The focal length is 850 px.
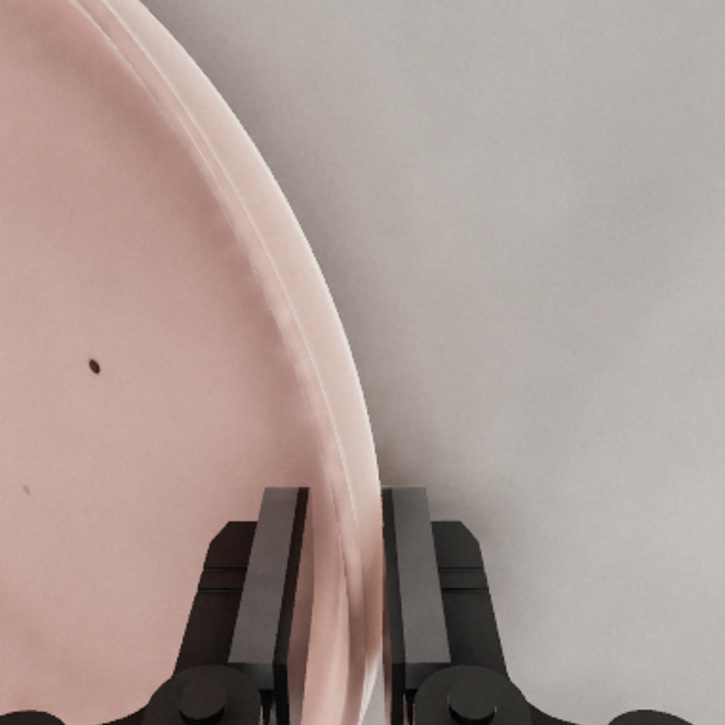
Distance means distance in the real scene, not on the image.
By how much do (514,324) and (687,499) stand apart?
0.112 feet

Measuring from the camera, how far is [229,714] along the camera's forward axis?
88 millimetres

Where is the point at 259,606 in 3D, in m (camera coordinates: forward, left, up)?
(0.104, 0.012, -0.029)

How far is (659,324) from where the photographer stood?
112 millimetres

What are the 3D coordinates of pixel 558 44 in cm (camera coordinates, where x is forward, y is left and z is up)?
(10.4, -2.4, 3.9)

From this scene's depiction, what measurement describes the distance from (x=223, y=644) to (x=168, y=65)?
0.070 metres

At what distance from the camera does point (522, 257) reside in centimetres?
11.8

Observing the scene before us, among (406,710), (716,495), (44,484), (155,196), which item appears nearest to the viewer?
(406,710)

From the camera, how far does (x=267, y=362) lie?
13.7 centimetres

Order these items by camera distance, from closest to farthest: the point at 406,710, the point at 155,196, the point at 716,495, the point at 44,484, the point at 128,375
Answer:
the point at 406,710 < the point at 716,495 < the point at 155,196 < the point at 128,375 < the point at 44,484

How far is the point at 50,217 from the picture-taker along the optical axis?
15.4cm

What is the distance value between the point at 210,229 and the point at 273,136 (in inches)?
0.68

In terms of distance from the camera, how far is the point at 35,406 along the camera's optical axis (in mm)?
179

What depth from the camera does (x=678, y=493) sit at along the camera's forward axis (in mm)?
120

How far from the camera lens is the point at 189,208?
13.4 centimetres

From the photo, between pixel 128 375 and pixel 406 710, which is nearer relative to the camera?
pixel 406 710

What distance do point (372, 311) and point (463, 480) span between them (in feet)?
0.103

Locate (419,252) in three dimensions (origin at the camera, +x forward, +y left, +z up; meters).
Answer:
(0.126, -0.008, 0.016)

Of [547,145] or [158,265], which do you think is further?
[158,265]

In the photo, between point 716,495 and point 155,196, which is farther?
point 155,196

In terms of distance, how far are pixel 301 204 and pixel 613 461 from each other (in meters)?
0.061

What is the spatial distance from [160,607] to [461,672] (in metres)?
0.104

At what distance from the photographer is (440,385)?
133 millimetres
